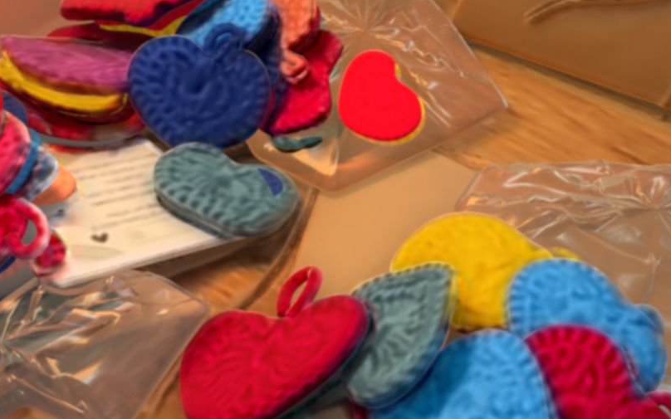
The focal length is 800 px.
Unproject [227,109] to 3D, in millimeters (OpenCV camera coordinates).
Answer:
(-36, -33, 272)

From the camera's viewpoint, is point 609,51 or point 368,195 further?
point 609,51

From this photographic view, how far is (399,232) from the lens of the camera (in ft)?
0.869

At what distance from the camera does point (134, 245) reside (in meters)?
0.235

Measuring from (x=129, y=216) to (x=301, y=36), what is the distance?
0.294ft

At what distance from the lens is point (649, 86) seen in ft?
1.012

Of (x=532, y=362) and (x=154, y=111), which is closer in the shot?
(x=532, y=362)

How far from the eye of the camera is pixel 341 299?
21.6cm

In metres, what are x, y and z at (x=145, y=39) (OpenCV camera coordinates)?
(-0.069, -0.062, 0.298)

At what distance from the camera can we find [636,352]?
19.9 centimetres

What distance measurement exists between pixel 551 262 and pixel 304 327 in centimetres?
7.0

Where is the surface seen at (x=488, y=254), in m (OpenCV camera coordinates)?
(0.044, 0.013, 0.230)

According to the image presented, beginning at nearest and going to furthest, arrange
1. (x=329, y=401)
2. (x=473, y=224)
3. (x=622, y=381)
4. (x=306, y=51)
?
(x=622, y=381) → (x=329, y=401) → (x=473, y=224) → (x=306, y=51)

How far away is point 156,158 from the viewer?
272 millimetres

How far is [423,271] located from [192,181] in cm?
8.2

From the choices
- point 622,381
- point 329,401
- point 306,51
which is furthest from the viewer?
point 306,51

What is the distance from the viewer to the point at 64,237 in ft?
0.758

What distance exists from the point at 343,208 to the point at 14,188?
10.2cm

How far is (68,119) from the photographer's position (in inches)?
10.41

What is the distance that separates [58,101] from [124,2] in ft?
0.154

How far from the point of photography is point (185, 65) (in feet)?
0.888

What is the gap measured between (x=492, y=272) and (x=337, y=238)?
5.8 centimetres

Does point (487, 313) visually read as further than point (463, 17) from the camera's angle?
No
